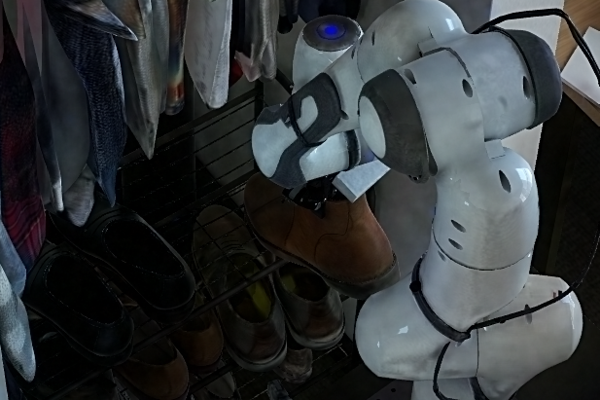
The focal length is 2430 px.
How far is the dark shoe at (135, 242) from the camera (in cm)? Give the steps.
Real size ≈ 8.8 cm
Endpoints: (111, 270), (150, 226)
Size in pixels = sqrt((150 - 111)^2 + (270 - 226)^2) = 59 px
Distance = focal length * real size / size in pixels = 2430 * 8.8 / 59 = 362.4 cm
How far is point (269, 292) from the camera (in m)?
3.62
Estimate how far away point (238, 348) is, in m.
3.62
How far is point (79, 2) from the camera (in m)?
2.78
